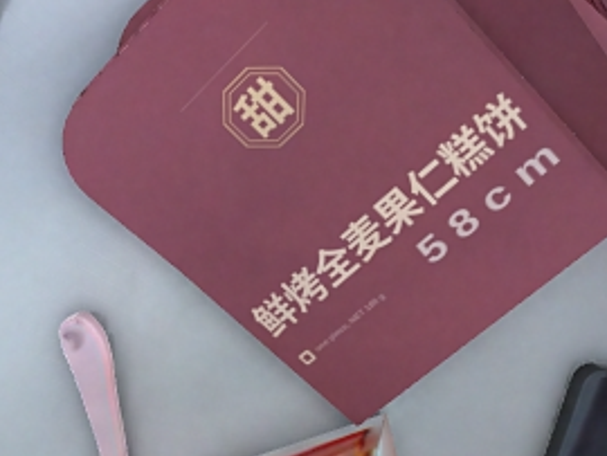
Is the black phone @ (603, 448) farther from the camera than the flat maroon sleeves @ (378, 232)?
yes
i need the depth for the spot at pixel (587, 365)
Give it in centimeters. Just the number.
28
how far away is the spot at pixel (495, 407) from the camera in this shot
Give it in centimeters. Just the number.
28
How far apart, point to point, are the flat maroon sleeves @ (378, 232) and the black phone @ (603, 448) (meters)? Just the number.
0.18
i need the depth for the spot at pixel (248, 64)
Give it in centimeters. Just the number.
17
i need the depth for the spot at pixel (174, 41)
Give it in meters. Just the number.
0.16
